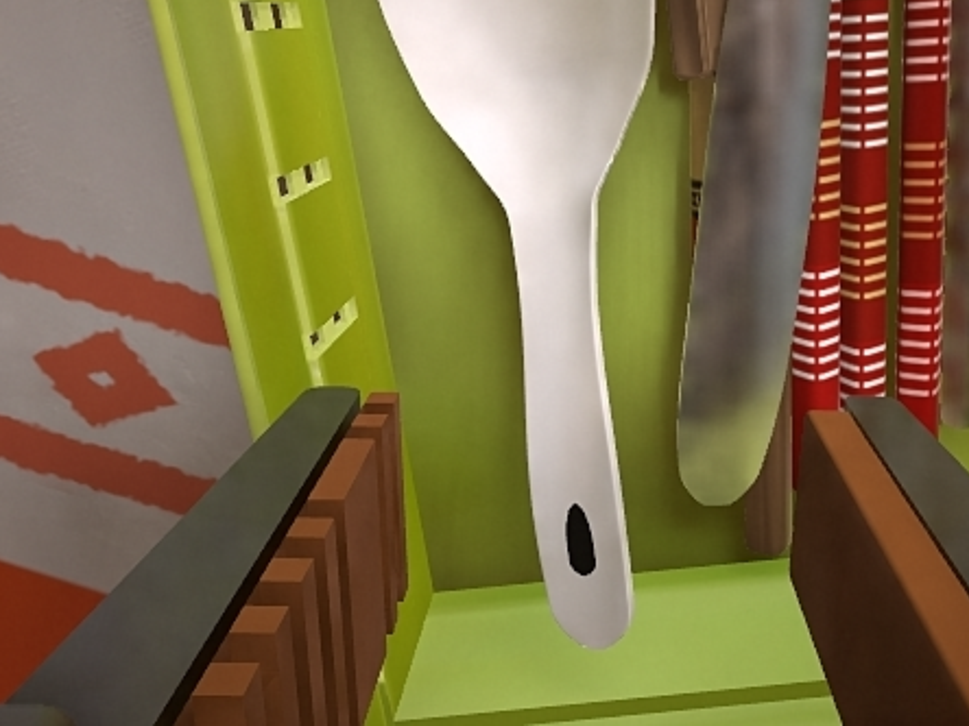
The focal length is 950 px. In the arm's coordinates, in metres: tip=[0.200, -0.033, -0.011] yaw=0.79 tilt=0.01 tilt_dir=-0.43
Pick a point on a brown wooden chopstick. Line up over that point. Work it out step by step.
Brown wooden chopstick: at (778, 491)
Going straight down, the gripper lands at: (596, 282)
Error right in the picture: about 0.030 m
Error up in the picture: about -0.037 m
Picture right, in the arm's axes = (cos(yaw), sin(yaw)) = (cos(0.79), sin(0.79)) = (0.704, 0.710)
Picture up, in the arm's axes = (-sin(yaw), cos(yaw)) = (-0.710, 0.704)
Move = error right * picture right + error up * picture up = 0.030 * (0.704, 0.710) + (-0.037) * (-0.710, 0.704) = (0.047, -0.005) m
New position = tip + move = (0.200, -0.033) + (0.047, -0.005) = (0.247, -0.038) m
Length of the move = sqrt(0.047^2 + (-0.005)^2) = 0.047 m
Already lined up (within 0.02 m)? 0.047 >= 0.02, so no
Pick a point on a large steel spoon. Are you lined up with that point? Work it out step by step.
Large steel spoon: at (767, 258)
Going straight down, the gripper lands at: (596, 282)
Error right in the picture: about 0.024 m
Error up in the picture: about 0.003 m
Picture right, in the arm's axes = (cos(yaw), sin(yaw)) = (cos(0.79), sin(0.79)) = (0.704, 0.710)
Picture up, in the arm's axes = (-sin(yaw), cos(yaw)) = (-0.710, 0.704)
Move = error right * picture right + error up * picture up = 0.024 * (0.704, 0.710) + 0.003 * (-0.710, 0.704) = (0.015, 0.019) m
New position = tip + move = (0.200, -0.033) + (0.015, 0.019) = (0.215, -0.014) m
Length of the move = sqrt(0.015^2 + 0.019^2) = 0.024 m
Lined up (within 0.02 m)? 0.024 >= 0.02, so no
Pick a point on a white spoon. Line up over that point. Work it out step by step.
White spoon: at (531, 11)
Going straight down, the gripper lands at: (596, 282)
Error right in the picture: about -0.010 m
Error up in the picture: about 0.034 m
Picture right, in the arm's axes = (cos(yaw), sin(yaw)) = (cos(0.79), sin(0.79)) = (0.704, 0.710)
Picture up, in the arm's axes = (-sin(yaw), cos(yaw)) = (-0.710, 0.704)
Move = error right * picture right + error up * picture up = -0.010 * (0.704, 0.710) + 0.034 * (-0.710, 0.704) = (-0.031, 0.017) m
New position = tip + move = (0.200, -0.033) + (-0.031, 0.017) = (0.169, -0.016) m
Length of the move = sqrt((-0.031)^2 + 0.017^2) = 0.035 m
Already lined up (within 0.02 m)? 0.035 >= 0.02, so no
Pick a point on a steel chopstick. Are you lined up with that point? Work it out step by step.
Steel chopstick: at (965, 284)
Going straight down, the gripper lands at: (596, 282)
Error right in the picture: about 0.055 m
Error up in the picture: about -0.003 m
Picture right, in the arm's axes = (cos(yaw), sin(yaw)) = (cos(0.79), sin(0.79)) = (0.704, 0.710)
Picture up, in the arm's axes = (-sin(yaw), cos(yaw)) = (-0.710, 0.704)
Move = error right * picture right + error up * picture up = 0.055 * (0.704, 0.710) + (-0.003) * (-0.710, 0.704) = (0.041, 0.037) m
New position = tip + move = (0.200, -0.033) + (0.041, 0.037) = (0.241, 0.004) m
Length of the move = sqrt(0.041^2 + 0.037^2) = 0.055 m
Lined up (within 0.02 m)? 0.055 >= 0.02, so no
